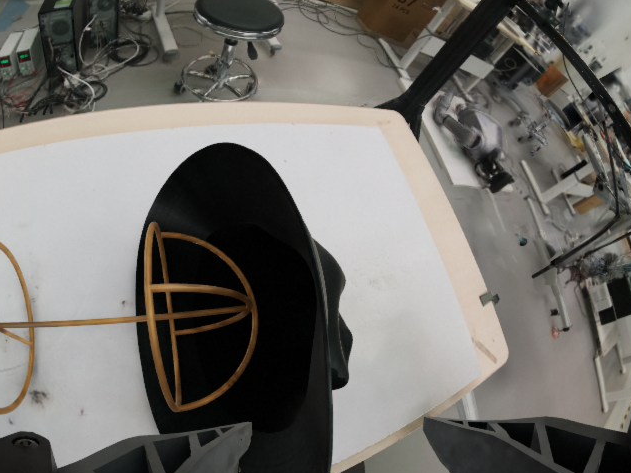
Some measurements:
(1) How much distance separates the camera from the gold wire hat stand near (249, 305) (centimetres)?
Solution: Roughly 26.4 centimetres.
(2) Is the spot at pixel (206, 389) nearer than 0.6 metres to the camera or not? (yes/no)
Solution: Yes.
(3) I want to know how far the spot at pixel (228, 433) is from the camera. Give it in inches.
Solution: Roughly 2.5 inches.
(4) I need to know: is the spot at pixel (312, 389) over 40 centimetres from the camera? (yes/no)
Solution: No.
